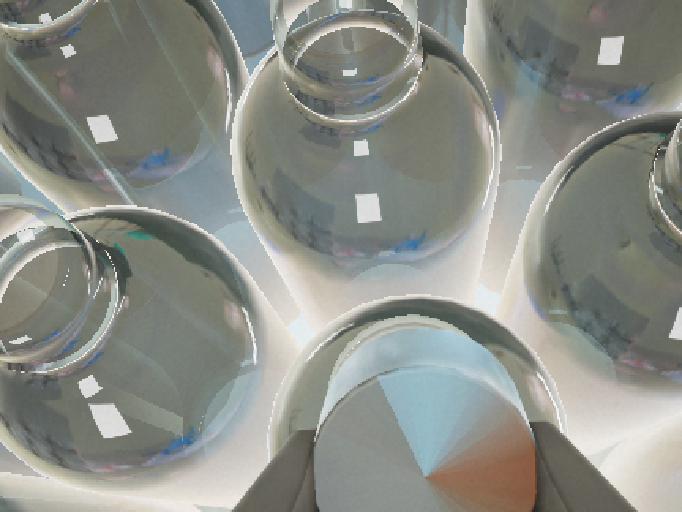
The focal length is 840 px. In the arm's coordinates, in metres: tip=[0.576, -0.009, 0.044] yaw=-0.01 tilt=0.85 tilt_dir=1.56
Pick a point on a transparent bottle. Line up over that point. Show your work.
Transparent bottle: at (663, 207)
Where the gripper would land: (424, 482)
Gap right in the image ≈ 0.043 m
Gap up in the image ≈ 0.042 m
Image right, in the arm's axes = (cos(yaw), sin(yaw)) = (cos(-0.01), sin(-0.01)) = (1.000, -0.010)
Image up, in the arm's axes = (-sin(yaw), cos(yaw)) = (0.010, 1.000)
Move = gap right × image right + gap up × image up = 0.043 × (1.000, -0.010) + 0.042 × (0.010, 1.000) = (0.043, 0.042) m
Goal = tip + move = (0.576, -0.009) + (0.043, 0.042) = (0.619, 0.033) m
Length of the move = √(0.043² + 0.042²) = 0.060 m
Already lined up (within 0.02 m)? 0.060 ≥ 0.02, so no
